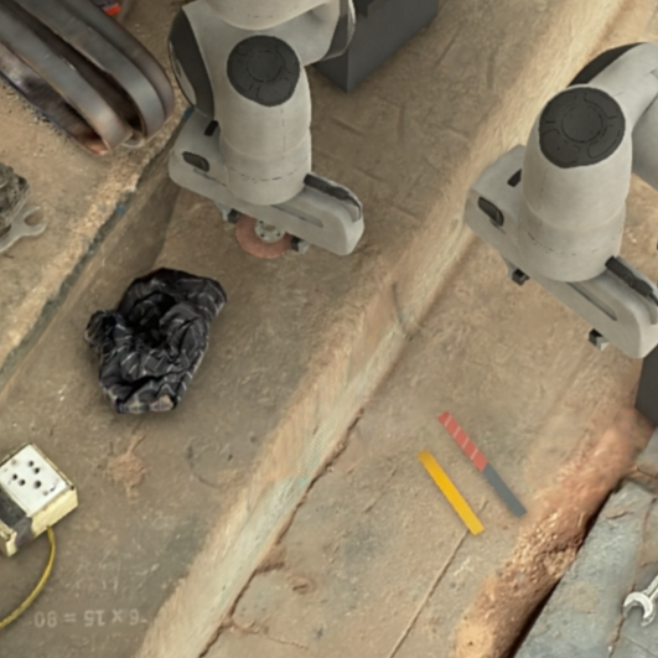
**Question:** From where this photo was taken, how far away is the reddish cutting disc seen at (254, 245)?
**Answer:** The photo places the reddish cutting disc seen at (254, 245) at a depth of 3.46 m.

**Question:** Compute the norm of the vector from the dark striped rag seen at (140, 336) to the socket box seen at (26, 485).
**Answer:** Measured point to point, the dark striped rag seen at (140, 336) and the socket box seen at (26, 485) are 0.20 m apart.

**Question:** How far off is the socket box seen at (26, 485) from whoever took this picture?
**Answer:** The depth of the socket box seen at (26, 485) is 3.37 m.

**Question:** Give the range difference of the spot at (170, 267) relative to the spot at (522, 218).
**Answer:** Compared with the spot at (522, 218), the spot at (170, 267) is farther from the lens by 0.70 m.

**Question:** What's the distance from my viewpoint to the spot at (493, 254)?
**Answer:** The depth of the spot at (493, 254) is 3.72 m.

**Question:** How far away does the dark striped rag seen at (140, 336) sit from the point where this was shot?
**Answer:** The distance from the camera to the dark striped rag seen at (140, 336) is 3.45 m.

**Question:** What depth does the camera see the spot at (182, 226) at?
**Answer:** The estimated depth of the spot at (182, 226) from the camera is 3.56 m.

**Question:** How far does the spot at (363, 620) sit from the reddish cutting disc seen at (254, 245)?
**Answer:** A straight line from the reddish cutting disc seen at (254, 245) to the spot at (363, 620) would be 0.39 m long.

